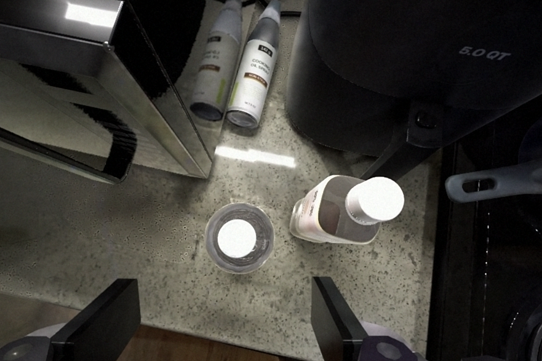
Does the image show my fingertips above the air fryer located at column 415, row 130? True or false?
false
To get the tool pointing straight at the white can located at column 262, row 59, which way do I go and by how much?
right: 2.5 cm and up: 20.5 cm
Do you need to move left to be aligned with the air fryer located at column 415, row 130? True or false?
false
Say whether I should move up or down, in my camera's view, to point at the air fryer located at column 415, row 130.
up
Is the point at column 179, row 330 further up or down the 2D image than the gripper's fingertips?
down
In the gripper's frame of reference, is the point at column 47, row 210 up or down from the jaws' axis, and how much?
down: 2.0 cm
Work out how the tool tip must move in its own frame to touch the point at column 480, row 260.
right: 29.6 cm, down: 6.8 cm and forward: 19.0 cm
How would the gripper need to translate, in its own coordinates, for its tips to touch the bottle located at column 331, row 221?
right: 7.8 cm, up: 0.6 cm and forward: 10.0 cm
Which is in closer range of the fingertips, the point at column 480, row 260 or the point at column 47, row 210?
the point at column 480, row 260
